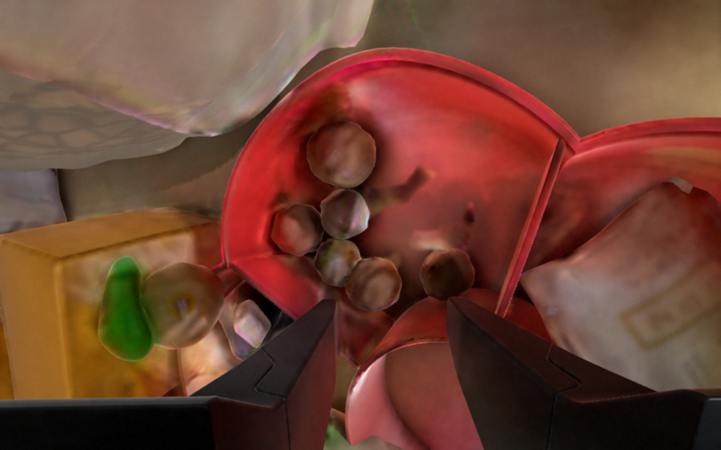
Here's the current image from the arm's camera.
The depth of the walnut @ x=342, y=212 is 17.2 cm.
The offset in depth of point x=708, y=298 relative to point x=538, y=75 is -3.1 cm.
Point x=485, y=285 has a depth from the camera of 17.3 cm.
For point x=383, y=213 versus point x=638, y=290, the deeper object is point x=383, y=213.
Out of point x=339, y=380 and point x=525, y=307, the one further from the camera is point x=339, y=380.
